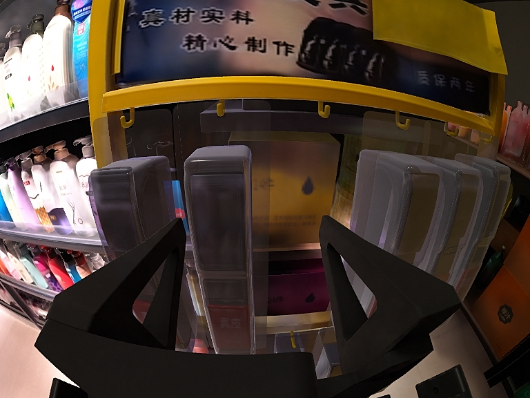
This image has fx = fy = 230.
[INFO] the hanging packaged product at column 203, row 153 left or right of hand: left
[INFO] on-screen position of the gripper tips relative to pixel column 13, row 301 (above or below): above
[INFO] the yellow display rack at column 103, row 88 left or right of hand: left
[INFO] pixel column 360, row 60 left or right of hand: right
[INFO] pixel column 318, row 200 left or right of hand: right
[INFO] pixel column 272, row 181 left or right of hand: right
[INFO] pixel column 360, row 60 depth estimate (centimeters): 21.1
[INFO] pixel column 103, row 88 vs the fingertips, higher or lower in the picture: higher
